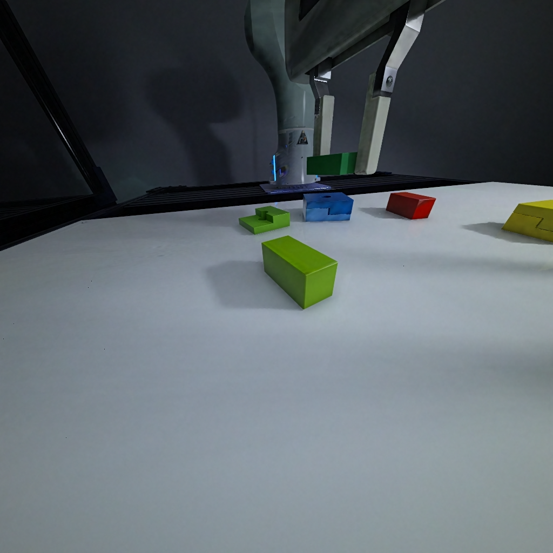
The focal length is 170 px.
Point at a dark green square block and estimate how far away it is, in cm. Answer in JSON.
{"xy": [331, 164], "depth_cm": 19.7}
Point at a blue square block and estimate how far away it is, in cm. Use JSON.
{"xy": [334, 205], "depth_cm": 26.0}
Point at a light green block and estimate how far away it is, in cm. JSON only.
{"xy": [267, 217], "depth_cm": 25.8}
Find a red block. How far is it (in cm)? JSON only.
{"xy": [416, 210], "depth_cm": 25.4}
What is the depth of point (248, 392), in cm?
7.9
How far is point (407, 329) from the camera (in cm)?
10.2
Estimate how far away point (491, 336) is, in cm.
9.6
